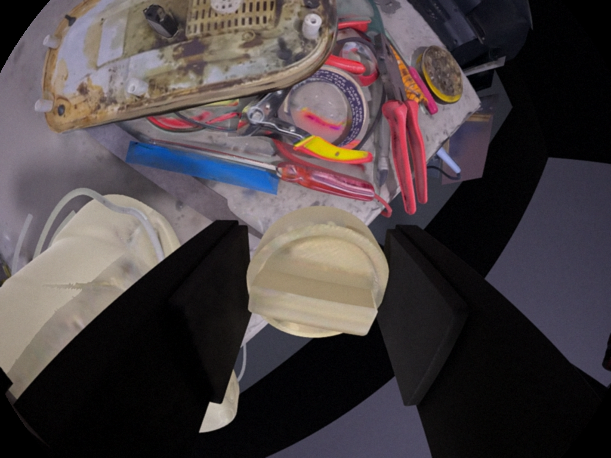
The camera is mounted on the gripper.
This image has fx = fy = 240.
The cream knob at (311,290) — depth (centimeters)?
5.7 cm
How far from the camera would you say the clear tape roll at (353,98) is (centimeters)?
24.1 cm
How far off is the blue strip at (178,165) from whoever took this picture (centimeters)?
21.8 cm
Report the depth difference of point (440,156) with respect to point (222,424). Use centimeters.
11.5 cm
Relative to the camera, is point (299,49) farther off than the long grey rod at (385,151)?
no
